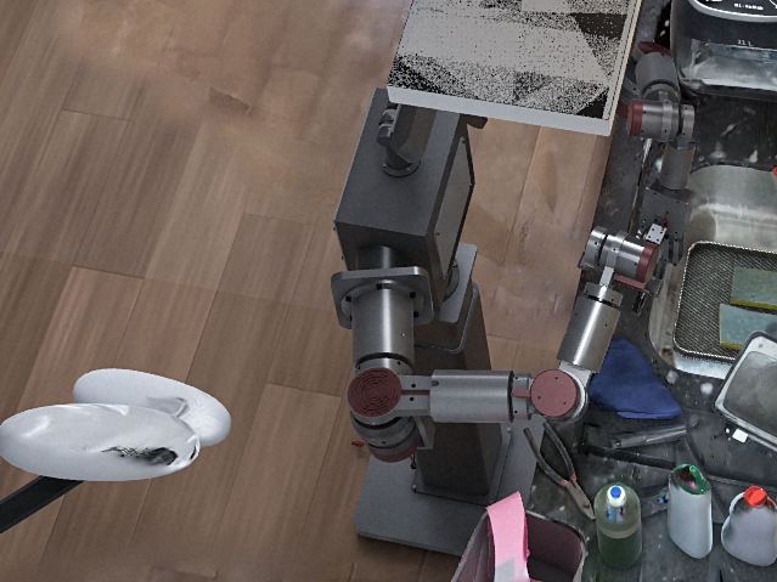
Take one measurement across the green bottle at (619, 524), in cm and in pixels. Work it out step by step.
Real size ≈ 7.3 cm
Endpoints: (595, 526), (640, 523)
Size in pixels = sqrt((640 - 595)^2 + (526 - 523)^2) = 45 px
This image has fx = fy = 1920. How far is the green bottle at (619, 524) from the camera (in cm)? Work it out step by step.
Depth = focal length * real size / size in pixels = 1920 * 7.3 / 45 = 311.5 cm
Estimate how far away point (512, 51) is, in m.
1.736
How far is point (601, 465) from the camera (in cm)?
340.6
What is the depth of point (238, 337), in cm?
465.0
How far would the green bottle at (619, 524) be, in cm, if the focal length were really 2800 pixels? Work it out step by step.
Depth = focal length * real size / size in pixels = 2800 * 7.3 / 45 = 454.2 cm
